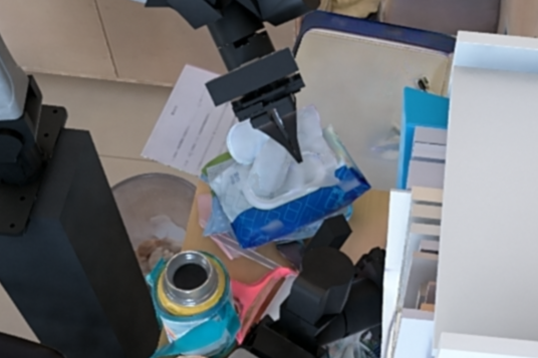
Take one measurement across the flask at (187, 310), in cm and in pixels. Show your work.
Real size ~ 8.6 cm
Endpoints: (156, 311), (234, 310)
Size in the image = sqrt((234 - 156)**2 + (311 - 310)**2) = 78 px
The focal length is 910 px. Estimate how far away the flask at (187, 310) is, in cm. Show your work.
Depth = focal length * real size / size in the image = 910 * 8.6 / 78 = 100.3 cm
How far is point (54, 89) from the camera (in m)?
2.238
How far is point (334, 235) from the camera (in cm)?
102.7
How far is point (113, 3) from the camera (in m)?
1.969
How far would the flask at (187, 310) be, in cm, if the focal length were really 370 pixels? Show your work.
Depth = focal length * real size / size in the image = 370 * 8.6 / 78 = 40.8 cm
